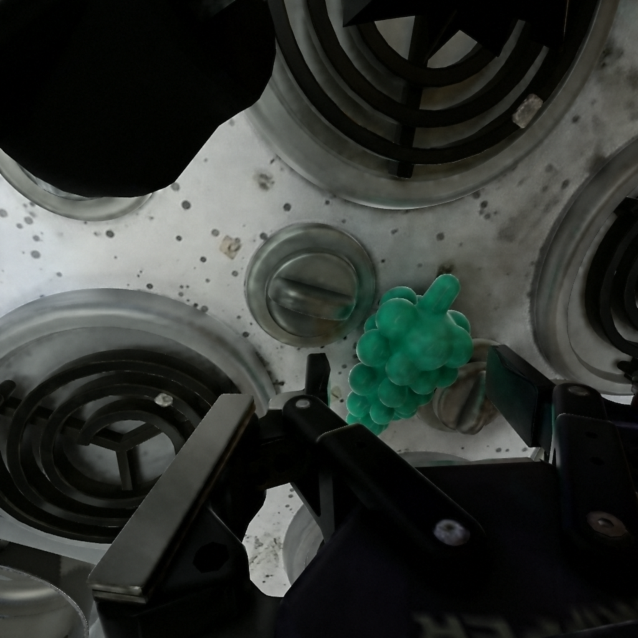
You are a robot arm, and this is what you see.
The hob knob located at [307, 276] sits 6.1 in from the camera.
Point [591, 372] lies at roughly 8.0 in from the camera.
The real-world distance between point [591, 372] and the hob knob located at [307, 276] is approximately 6.0 in.
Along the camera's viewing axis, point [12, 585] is 11.9 in out.
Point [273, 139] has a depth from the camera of 5.4 in.
